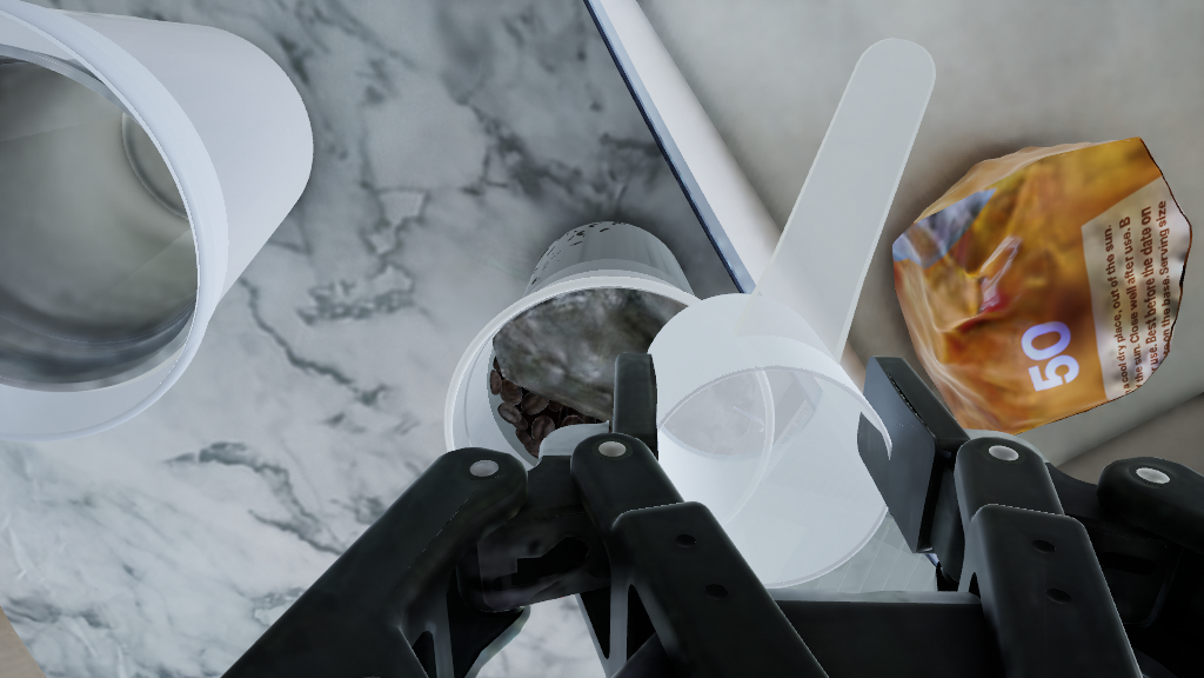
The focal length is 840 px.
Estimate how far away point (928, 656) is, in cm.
8.9
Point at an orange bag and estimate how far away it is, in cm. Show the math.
Location: (1011, 287)
Edges: (1008, 154), (1093, 408)
Span in the image = sqrt((1093 - 1008)**2 + (408 - 154)**2) = 268 px
Actual span ~ 9.5 cm
Depth = focal length * actual span / span in the image = 840 * 9.5 / 268 = 29.8 cm
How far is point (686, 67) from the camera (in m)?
0.32
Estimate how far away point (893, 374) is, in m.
0.15
